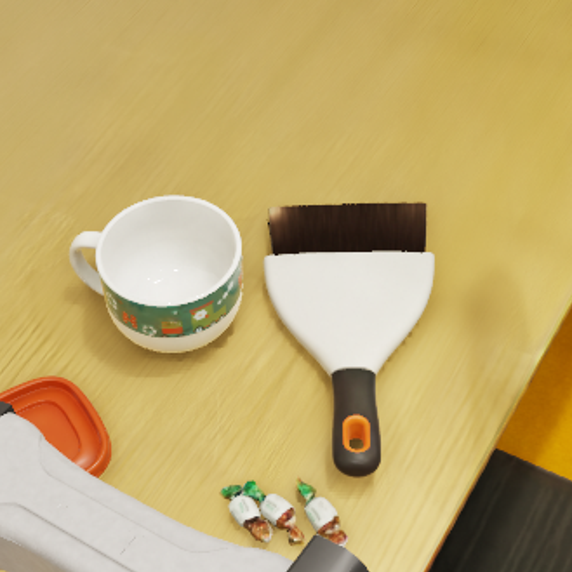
Estimate the camera's range to the spot at pixel (527, 324). Answer in m.
1.05
am i right that the spot at pixel (478, 223) is further from camera than the spot at pixel (162, 33)
Answer yes or no.
No.
I need to know which of the spot at pixel (459, 478) and the spot at pixel (219, 28) is farther from the camera.
spot at pixel (219, 28)
Distance of the spot at pixel (459, 72) from the lens (m)?
1.25
Where along the depth axis is the spot at pixel (284, 26), counting from the camera (m)?
1.30
Tell me how far it is between the spot at pixel (478, 223) and the spot at pixel (527, 324). Answer in m.
0.12
